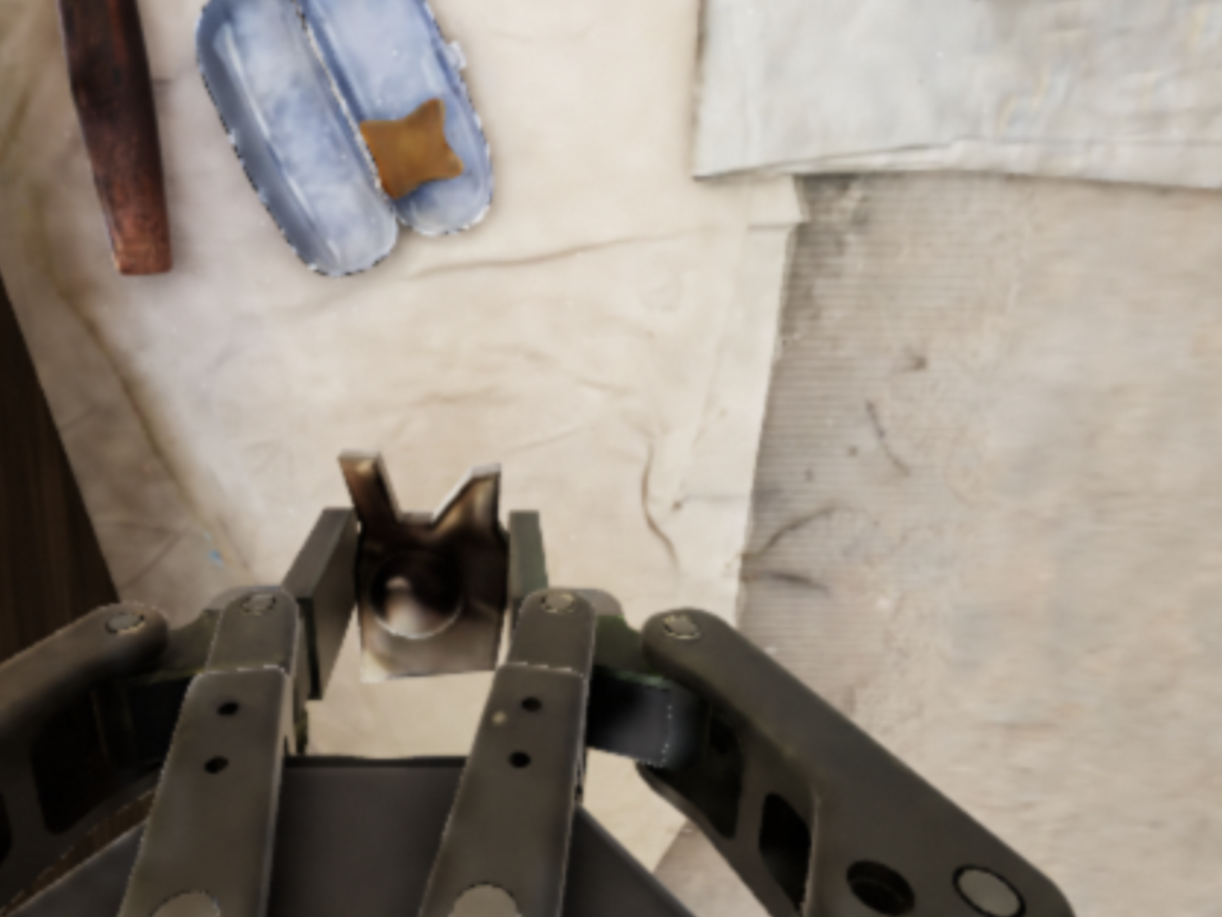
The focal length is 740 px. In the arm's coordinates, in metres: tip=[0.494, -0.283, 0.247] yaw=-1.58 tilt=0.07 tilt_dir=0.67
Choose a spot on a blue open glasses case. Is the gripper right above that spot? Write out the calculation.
Blue open glasses case: at (347, 218)
Where the gripper would land: (494, 345)
Gap right in the picture ≈ -0.084 m
Gap up in the picture ≈ 0.071 m
Picture right, in the arm's axes = (cos(yaw), sin(yaw)) = (cos(-1.58), sin(-1.58)) = (-0.009, -1.000)
Picture up, in the arm's axes = (-sin(yaw), cos(yaw)) = (1.000, -0.009)
Move = gap right × picture right + gap up × picture up = -0.084 × (-0.009, -1.000) + 0.071 × (1.000, -0.009) = (0.072, 0.083) m
New position = tip + move = (0.494, -0.283) + (0.072, 0.083) = (0.566, -0.200) m
Distance to move = √(0.072² + 0.083²) = 0.110 m
Lined up (within 0.02 m)? 0.110 ≥ 0.02, so no
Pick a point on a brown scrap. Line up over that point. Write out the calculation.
Brown scrap: at (408, 159)
Where the gripper would land: (494, 345)
Gap right in the picture ≈ -0.048 m
Gap up in the picture ≈ 0.103 m
Picture right, in the arm's axes = (cos(yaw), sin(yaw)) = (cos(-1.58), sin(-1.58)) = (-0.009, -1.000)
Picture up, in the arm's axes = (-sin(yaw), cos(yaw)) = (1.000, -0.009)
Move = gap right × picture right + gap up × picture up = -0.048 × (-0.009, -1.000) + 0.103 × (1.000, -0.009) = (0.103, 0.047) m
New position = tip + move = (0.494, -0.283) + (0.103, 0.047) = (0.597, -0.236) m
Distance to move = √(0.103² + 0.047²) = 0.113 m
Already lined up (within 0.02 m)? 0.113 ≥ 0.02, so no
